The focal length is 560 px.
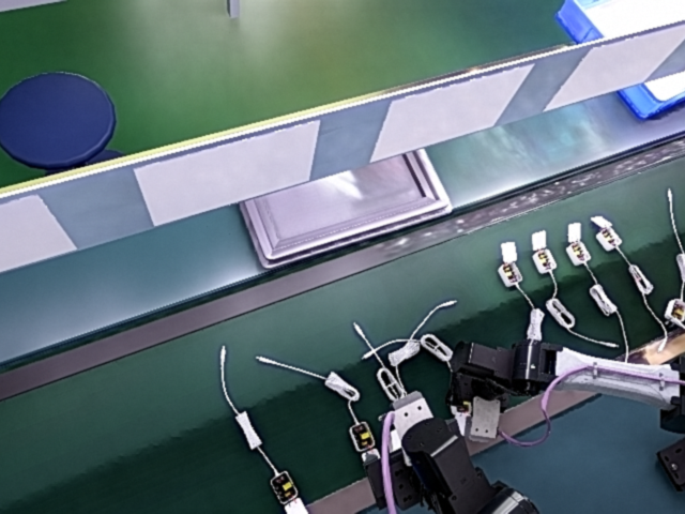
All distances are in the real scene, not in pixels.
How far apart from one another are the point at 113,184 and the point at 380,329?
27.75 inches

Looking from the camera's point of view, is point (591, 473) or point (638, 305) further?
point (638, 305)

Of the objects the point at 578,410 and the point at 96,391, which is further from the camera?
the point at 578,410

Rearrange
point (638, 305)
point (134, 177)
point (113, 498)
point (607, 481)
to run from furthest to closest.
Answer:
point (638, 305) → point (607, 481) → point (113, 498) → point (134, 177)

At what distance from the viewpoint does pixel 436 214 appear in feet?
4.16

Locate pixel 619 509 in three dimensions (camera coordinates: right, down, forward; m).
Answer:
(0.558, 0.508, 1.121)

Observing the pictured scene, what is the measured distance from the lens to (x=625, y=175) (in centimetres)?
143.8

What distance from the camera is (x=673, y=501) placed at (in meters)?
1.14

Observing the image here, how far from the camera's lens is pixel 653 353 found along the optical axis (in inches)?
49.26

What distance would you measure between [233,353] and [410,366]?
36.4 centimetres

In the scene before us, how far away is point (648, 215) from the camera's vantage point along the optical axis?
1.41 metres

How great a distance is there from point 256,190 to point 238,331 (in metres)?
0.47

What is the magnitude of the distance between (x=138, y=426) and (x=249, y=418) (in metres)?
0.20

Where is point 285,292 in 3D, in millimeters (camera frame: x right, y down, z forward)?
(-121, 75, 1180)

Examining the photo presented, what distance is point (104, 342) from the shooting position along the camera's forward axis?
42.83 inches

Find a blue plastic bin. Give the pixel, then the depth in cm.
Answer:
(644, 107), 147.5 cm

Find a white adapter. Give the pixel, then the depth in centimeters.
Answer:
(285, 487), 102.4 centimeters

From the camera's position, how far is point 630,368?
872 mm

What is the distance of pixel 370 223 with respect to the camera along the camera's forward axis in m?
1.22
